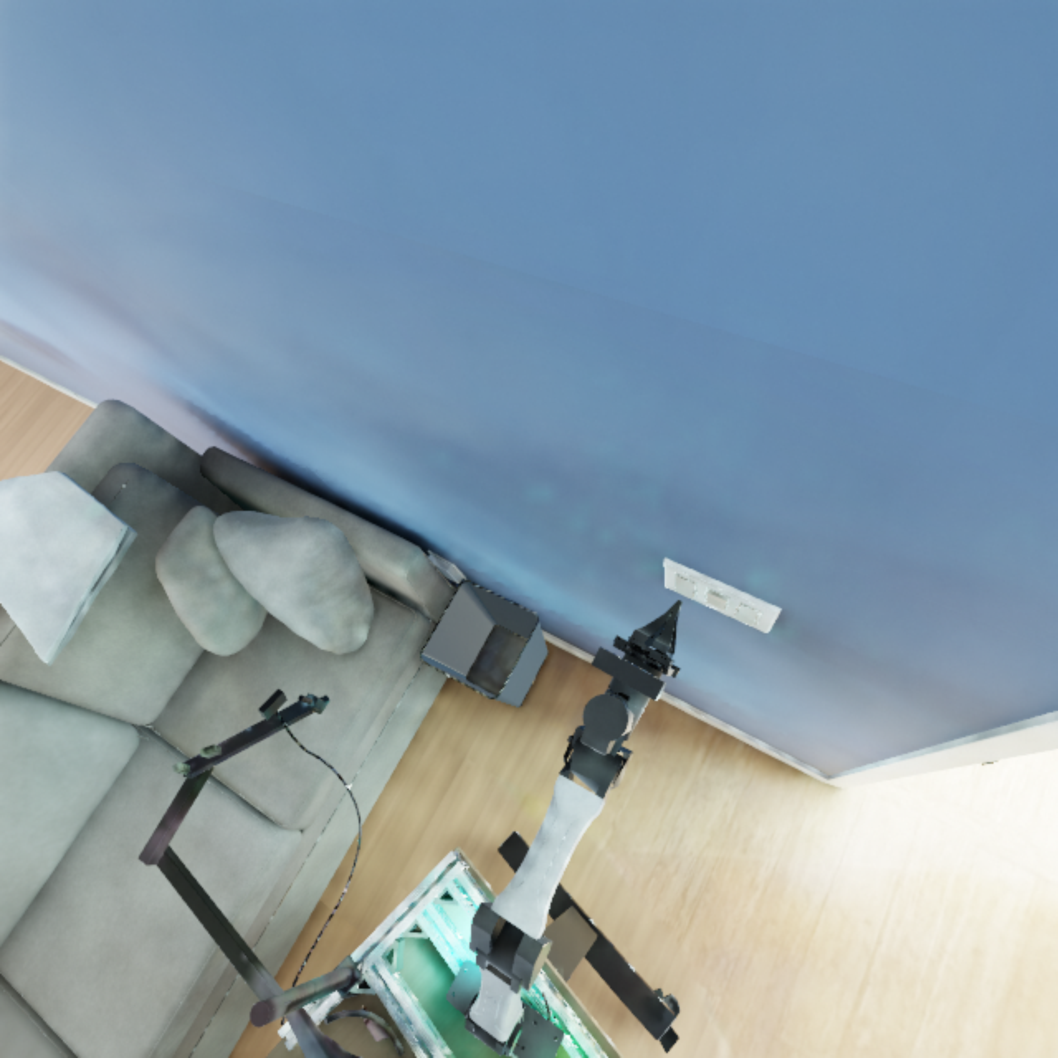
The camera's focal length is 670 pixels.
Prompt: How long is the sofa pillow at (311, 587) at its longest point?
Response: Probably 0.44 metres.

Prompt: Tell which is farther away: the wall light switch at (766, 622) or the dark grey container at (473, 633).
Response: It's the dark grey container.

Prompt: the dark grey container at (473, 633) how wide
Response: About 0.27 metres, judging by the image.

